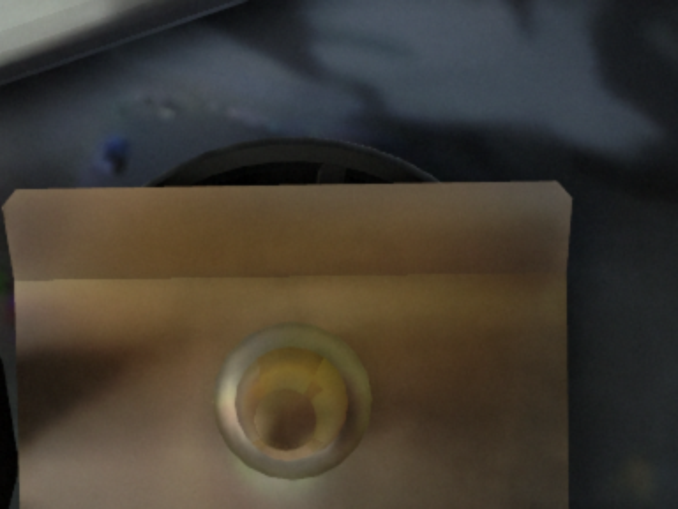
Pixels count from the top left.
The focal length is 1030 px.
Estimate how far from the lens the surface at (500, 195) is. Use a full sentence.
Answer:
The surface at (500, 195) appears at a camera distance of 3.6 inches.
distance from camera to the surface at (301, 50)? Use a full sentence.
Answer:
From the look of it, the surface at (301, 50) is 4.6 inches from the camera.
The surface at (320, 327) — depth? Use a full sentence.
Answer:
The camera depth at the surface at (320, 327) is 3.8 inches.
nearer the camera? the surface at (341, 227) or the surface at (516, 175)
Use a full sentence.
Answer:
Between the surface at (341, 227) and the surface at (516, 175), the one closer to the camera is the surface at (341, 227).
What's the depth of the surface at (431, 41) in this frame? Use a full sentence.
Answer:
Along the camera's viewing axis, the surface at (431, 41) is 4.6 inches out.
